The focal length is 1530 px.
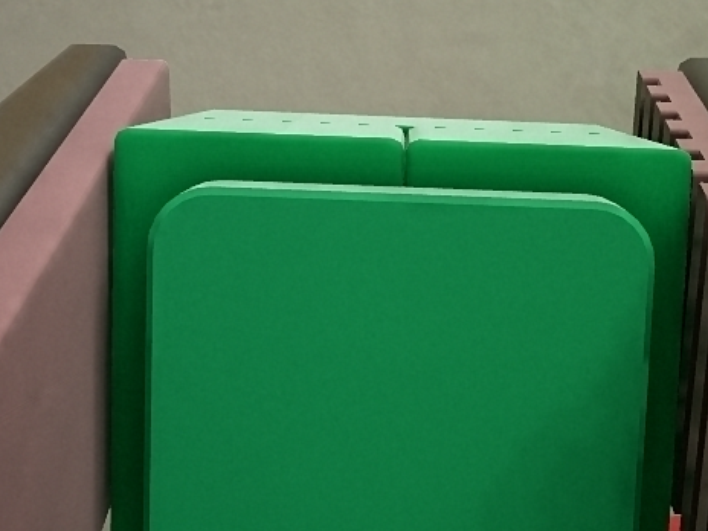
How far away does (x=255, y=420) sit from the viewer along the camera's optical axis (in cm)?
8.1

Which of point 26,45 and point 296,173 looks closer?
point 296,173

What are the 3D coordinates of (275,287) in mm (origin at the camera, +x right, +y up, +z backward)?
(-4, -1, -80)

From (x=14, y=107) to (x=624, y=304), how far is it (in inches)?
1.48

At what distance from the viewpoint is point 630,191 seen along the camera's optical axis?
84mm

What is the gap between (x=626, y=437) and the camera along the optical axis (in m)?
0.080

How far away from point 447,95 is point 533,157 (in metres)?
0.151

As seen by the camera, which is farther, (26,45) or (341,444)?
(26,45)

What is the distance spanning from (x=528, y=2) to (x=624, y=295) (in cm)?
15.7

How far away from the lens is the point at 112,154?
0.282ft

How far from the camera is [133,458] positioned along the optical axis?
0.283 ft

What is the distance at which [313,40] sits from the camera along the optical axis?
232 millimetres

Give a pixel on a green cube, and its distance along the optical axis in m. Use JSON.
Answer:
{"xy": [434, 479], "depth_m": 0.081}

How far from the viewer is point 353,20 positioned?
232 millimetres

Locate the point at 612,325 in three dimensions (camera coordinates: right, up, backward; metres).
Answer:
(0.014, -0.003, -0.080)

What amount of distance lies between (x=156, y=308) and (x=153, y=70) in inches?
1.06

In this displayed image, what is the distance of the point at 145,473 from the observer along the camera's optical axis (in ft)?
0.268
